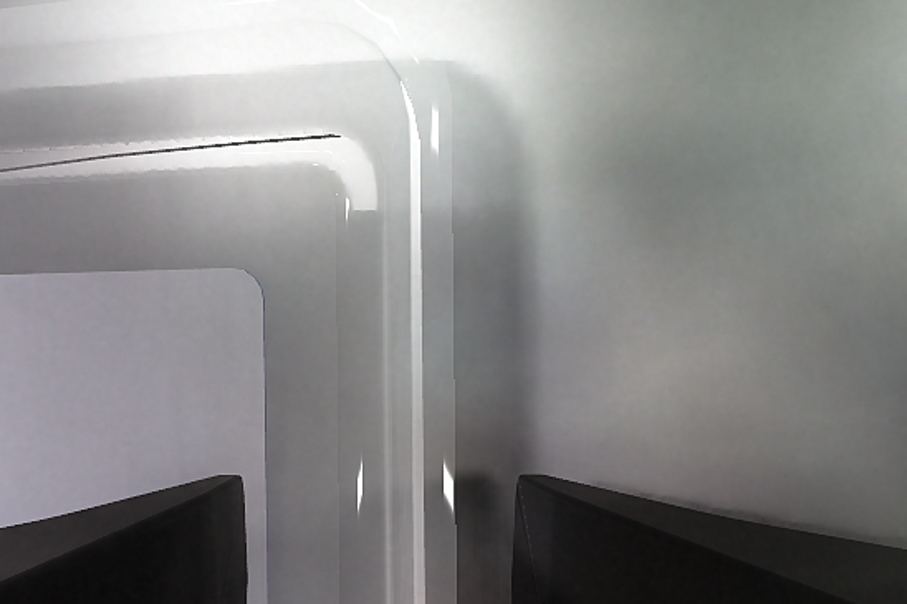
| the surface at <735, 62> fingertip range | 62 mm |
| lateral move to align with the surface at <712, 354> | right by 36 mm |
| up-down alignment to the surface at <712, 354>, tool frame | up by 16 mm |
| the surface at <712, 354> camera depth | 92 mm |
